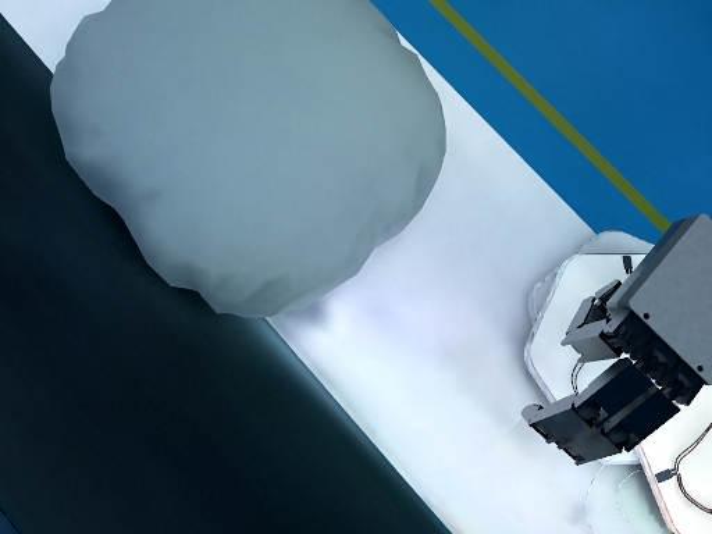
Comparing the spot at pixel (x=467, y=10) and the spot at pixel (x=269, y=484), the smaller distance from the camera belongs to the spot at pixel (x=269, y=484).
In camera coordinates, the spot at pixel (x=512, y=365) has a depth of 67.8 cm.
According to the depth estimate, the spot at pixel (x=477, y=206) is 72.2 cm from the camera.
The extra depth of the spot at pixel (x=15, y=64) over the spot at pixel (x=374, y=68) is 12.9 cm.
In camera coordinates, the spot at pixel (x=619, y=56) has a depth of 166.4 cm.
